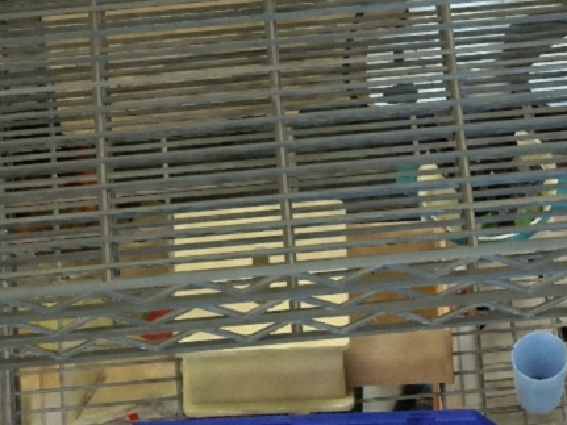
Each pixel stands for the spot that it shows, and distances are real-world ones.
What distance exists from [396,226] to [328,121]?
12.4 cm

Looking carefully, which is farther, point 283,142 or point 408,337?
point 408,337

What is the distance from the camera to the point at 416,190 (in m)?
2.494

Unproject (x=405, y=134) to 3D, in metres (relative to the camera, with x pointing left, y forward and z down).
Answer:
(-0.077, 2.429, -0.049)

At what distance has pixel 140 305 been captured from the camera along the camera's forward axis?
2.394m

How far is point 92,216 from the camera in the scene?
94.81 inches

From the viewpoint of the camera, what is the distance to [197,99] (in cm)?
245.1

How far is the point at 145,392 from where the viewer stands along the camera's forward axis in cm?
374.0

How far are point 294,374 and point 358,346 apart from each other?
0.204 ft

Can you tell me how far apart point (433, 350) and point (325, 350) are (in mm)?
102

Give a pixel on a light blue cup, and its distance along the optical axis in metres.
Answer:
[536, 357], 3.339 metres

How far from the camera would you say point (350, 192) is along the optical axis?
240.7cm

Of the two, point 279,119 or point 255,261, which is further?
point 255,261

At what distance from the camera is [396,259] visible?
2.370m

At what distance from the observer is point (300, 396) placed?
3346mm

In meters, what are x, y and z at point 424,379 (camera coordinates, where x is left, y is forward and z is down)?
(-0.123, 3.348, 0.146)

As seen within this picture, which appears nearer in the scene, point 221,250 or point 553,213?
point 553,213

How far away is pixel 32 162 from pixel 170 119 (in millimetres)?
1429
